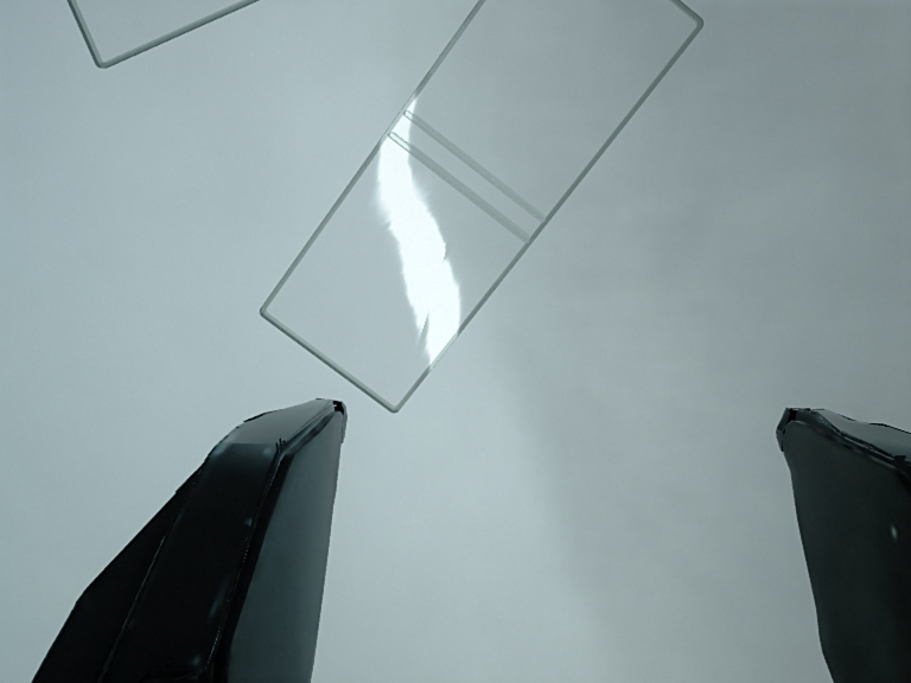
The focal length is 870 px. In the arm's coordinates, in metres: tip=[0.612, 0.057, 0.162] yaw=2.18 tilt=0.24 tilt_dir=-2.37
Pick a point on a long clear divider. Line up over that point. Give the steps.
Long clear divider: pixel (424, 275)
Where the gripper would land: (546, 278)
Error right in the image ≈ -0.028 m
Error up in the image ≈ 0.000 m
Image right, in the arm's axes = (cos(yaw), sin(yaw)) = (cos(2.18), sin(2.18)) = (-0.572, 0.820)
Image up, in the arm's axes = (-sin(yaw), cos(yaw)) = (-0.820, -0.572)
Move = error right × image right + error up × image up = -0.028 × (-0.572, 0.820) + 0.000 × (-0.820, -0.572) = (0.016, -0.023) m
Goal = tip + move = (0.612, 0.057) + (0.016, -0.023) = (0.628, 0.034) m
Length of the move = √(0.016² + (-0.023)²) = 0.028 m
Lined up before moving (within 0.02 m)? 0.028 ≥ 0.02, so no
